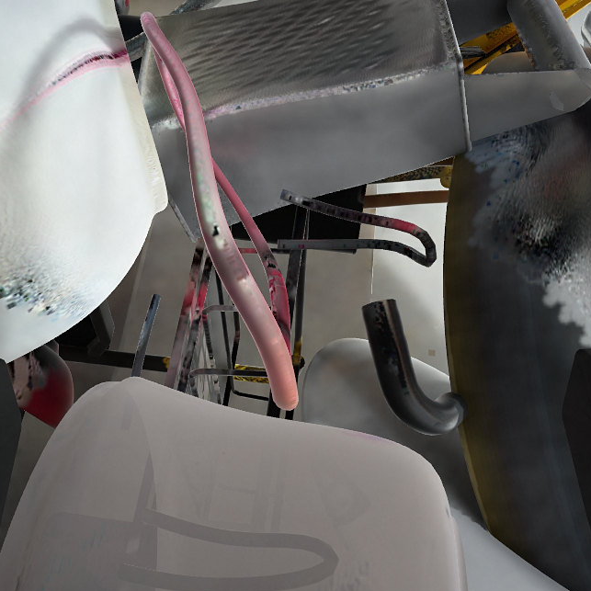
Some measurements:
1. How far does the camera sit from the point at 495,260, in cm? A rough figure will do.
The depth is 26 cm.
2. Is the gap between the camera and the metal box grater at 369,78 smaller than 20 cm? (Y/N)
N
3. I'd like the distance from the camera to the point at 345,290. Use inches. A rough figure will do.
It's 24 in away.
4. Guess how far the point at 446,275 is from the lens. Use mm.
That's 265 mm.
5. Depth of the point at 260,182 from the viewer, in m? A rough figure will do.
Maybe 0.28 m.
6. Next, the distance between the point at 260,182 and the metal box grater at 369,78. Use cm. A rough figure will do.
Approximately 6 cm.
